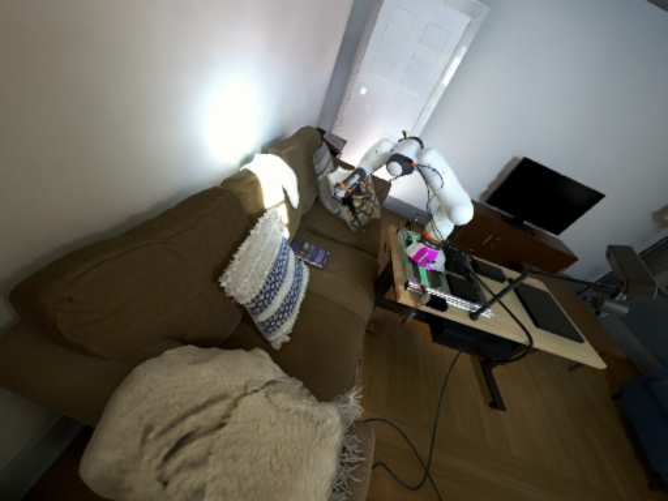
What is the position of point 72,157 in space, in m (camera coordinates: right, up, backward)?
(-0.614, 0.219, -0.577)

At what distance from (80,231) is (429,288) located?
4.148 ft

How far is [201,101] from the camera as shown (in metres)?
0.915

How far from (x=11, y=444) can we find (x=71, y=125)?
952 mm

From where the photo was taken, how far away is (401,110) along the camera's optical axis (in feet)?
9.186

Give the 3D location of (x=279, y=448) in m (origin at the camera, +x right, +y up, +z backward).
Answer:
(-0.121, -0.442, -0.550)

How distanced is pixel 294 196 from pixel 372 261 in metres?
0.659

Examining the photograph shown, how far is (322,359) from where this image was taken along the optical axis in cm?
103.3

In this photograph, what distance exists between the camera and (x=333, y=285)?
1.370 meters

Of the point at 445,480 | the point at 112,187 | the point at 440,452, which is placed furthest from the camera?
the point at 440,452

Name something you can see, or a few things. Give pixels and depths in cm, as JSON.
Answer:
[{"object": "purple book", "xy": [317, 257], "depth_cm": 147.7}, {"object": "white cloth", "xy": [277, 166], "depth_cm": 128.4}, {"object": "cream blanket", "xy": [291, 450], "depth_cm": 55.5}]

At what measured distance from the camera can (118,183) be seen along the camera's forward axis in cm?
72.0

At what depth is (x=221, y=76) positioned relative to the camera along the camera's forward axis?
3.162 ft

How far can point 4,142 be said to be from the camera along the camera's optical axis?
458 millimetres

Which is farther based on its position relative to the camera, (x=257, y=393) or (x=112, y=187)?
(x=112, y=187)

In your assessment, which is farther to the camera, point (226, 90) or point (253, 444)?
point (226, 90)

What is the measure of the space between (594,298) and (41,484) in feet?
5.672

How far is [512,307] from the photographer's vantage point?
53.28 inches
